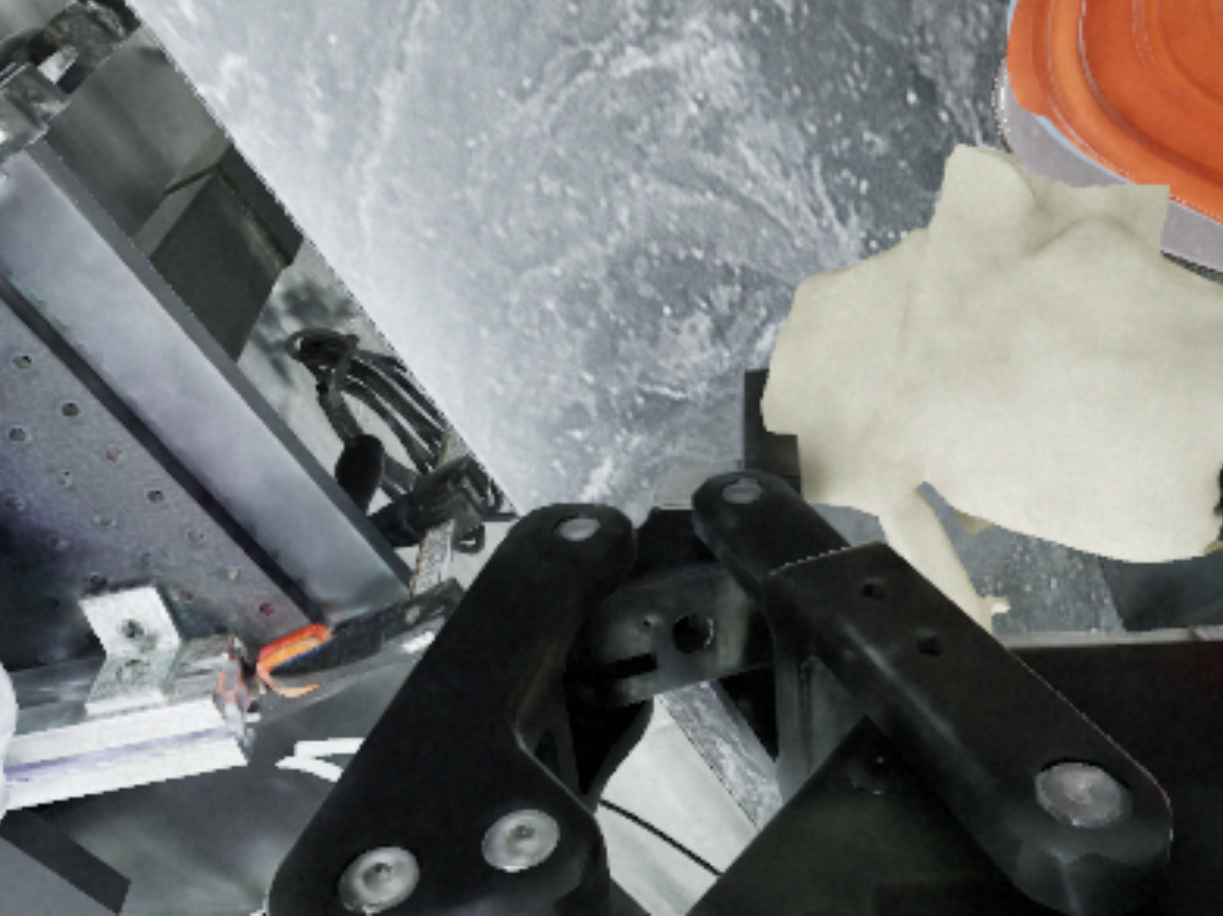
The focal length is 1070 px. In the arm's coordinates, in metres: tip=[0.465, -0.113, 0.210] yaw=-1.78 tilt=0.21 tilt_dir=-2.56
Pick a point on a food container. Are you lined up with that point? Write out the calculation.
Food container: at (1218, 254)
Where the gripper would land: (793, 109)
Error right in the image: about 0.109 m
Error up in the image: about -0.038 m
Image right, in the arm's axes = (cos(yaw), sin(yaw)) = (cos(-1.78), sin(-1.78)) = (-0.208, -0.978)
Image up, in the arm's axes = (-sin(yaw), cos(yaw)) = (0.978, -0.208)
Move = error right * image right + error up * image up = 0.109 * (-0.208, -0.978) + (-0.038) * (0.978, -0.208) = (-0.060, -0.099) m
New position = tip + move = (0.465, -0.113) + (-0.060, -0.099) = (0.405, -0.212) m
Length of the move = sqrt((-0.060)^2 + (-0.099)^2) = 0.116 m
Lined up (within 0.02 m)? 0.116 >= 0.02, so no
